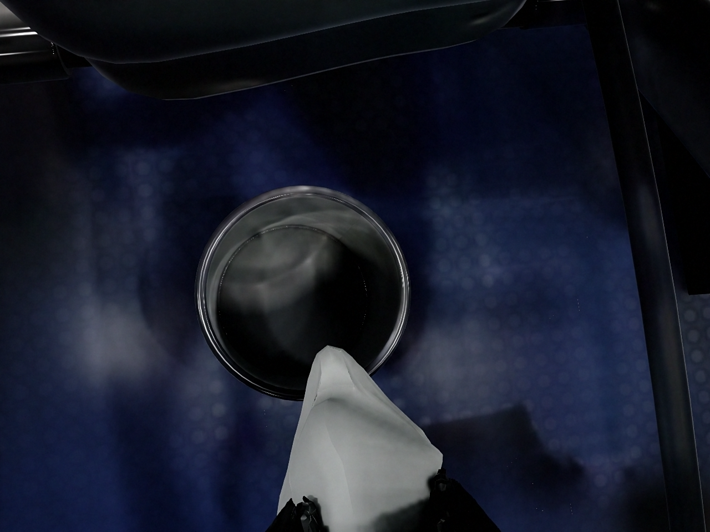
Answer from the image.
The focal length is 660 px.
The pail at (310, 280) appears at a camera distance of 38.8 inches.
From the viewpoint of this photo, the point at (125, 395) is 37.0 inches away.
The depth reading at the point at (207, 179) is 38.7 inches.
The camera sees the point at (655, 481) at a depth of 41.1 inches.
